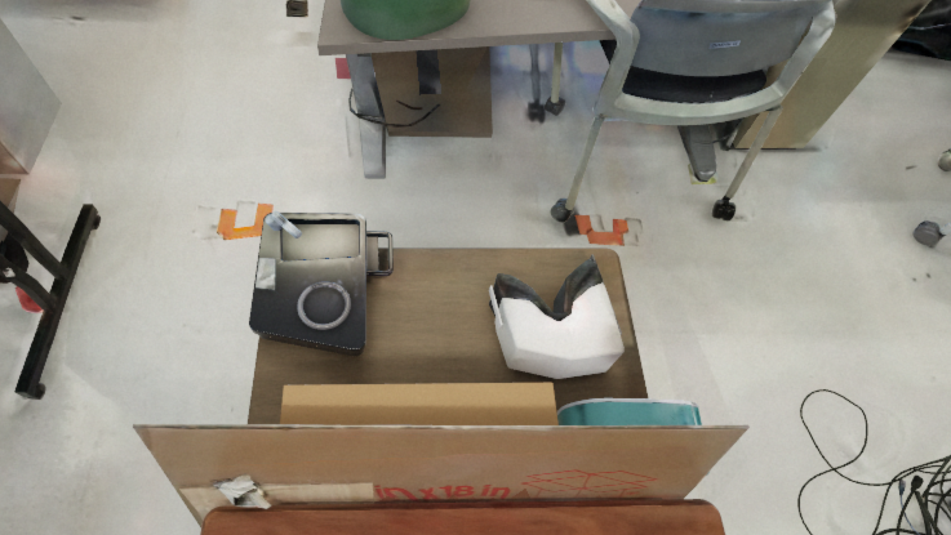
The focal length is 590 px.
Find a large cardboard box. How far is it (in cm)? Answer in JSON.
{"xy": [199, 451], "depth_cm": 60.3}
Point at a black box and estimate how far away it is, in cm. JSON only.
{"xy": [292, 304], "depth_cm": 90.7}
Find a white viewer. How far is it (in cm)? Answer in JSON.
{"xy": [533, 350], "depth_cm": 83.1}
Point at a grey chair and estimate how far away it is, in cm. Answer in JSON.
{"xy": [671, 44], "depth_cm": 133.1}
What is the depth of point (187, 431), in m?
0.57
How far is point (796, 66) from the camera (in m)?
1.41
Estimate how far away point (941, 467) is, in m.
1.44
